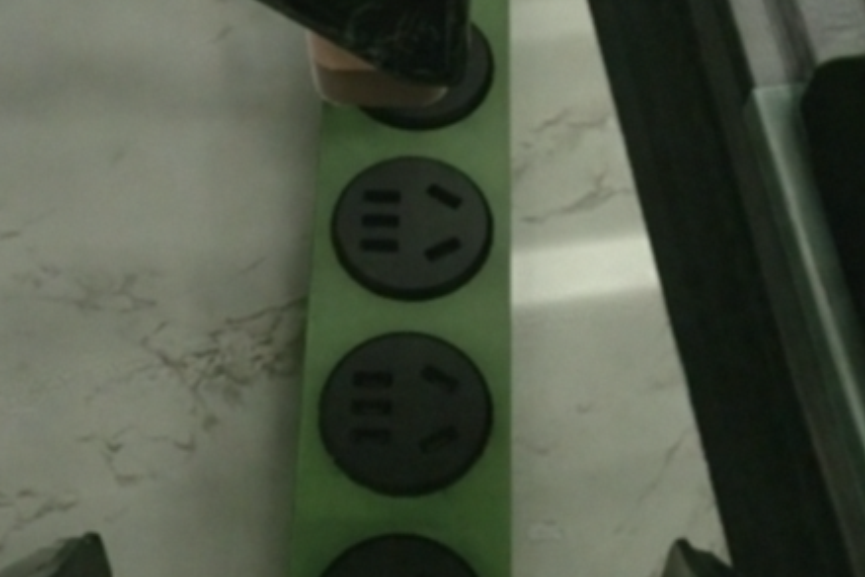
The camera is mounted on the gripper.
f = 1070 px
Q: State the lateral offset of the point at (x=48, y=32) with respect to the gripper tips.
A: Left: 10.2 cm
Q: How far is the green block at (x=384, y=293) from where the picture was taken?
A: 23.8 cm
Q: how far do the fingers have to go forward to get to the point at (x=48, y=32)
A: 19.2 cm
